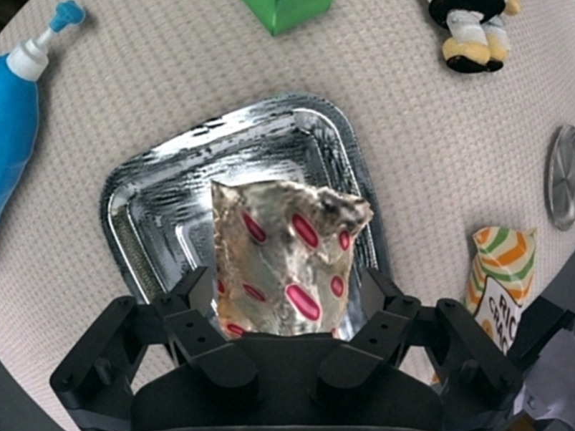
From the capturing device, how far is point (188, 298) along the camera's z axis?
0.350 feet

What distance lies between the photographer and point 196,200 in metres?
0.174

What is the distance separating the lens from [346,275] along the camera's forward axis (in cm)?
16.9

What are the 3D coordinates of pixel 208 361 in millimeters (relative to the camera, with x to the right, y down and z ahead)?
(-20, 36, 57)

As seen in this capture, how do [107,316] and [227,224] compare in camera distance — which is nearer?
[107,316]

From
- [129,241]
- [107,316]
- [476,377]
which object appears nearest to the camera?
[476,377]

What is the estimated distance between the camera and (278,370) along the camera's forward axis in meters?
0.065

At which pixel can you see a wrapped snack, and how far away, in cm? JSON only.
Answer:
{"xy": [283, 253], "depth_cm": 14.2}

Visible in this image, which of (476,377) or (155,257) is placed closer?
(476,377)

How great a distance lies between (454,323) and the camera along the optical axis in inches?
3.11

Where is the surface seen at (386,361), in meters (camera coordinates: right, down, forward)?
(0.028, 0.041, 0.064)

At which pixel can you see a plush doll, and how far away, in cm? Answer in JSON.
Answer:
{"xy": [479, 39], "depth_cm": 12.6}

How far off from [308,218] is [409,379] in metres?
0.097

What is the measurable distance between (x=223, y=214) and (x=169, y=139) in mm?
61

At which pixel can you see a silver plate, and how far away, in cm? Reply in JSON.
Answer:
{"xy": [564, 185], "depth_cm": 21.0}

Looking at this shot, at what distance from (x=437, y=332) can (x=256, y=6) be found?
20.9 cm

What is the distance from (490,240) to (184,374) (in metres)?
0.232

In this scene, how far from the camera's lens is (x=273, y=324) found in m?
0.157

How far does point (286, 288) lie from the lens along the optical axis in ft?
0.467

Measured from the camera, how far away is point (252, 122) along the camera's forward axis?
0.153 metres
